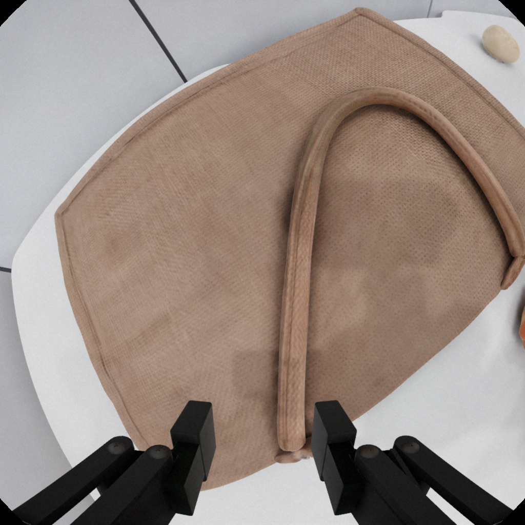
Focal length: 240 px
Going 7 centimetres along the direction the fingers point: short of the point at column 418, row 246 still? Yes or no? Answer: No.
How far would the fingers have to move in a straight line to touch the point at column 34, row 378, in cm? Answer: It's 33.5 centimetres.
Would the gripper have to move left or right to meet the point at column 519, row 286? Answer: Right!
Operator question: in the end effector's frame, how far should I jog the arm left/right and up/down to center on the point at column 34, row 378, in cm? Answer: To line the gripper up with the point at column 34, row 378 in its own frame, it should move 29.4 centimetres left and 9.3 centimetres down.
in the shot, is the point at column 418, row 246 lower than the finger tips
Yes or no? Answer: No.
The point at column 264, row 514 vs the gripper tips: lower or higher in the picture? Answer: The point at column 264, row 514 is lower in the picture.
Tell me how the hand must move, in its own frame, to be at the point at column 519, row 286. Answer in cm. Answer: You'd move 19.2 centimetres right, 3.5 centimetres up and 4.5 centimetres forward.
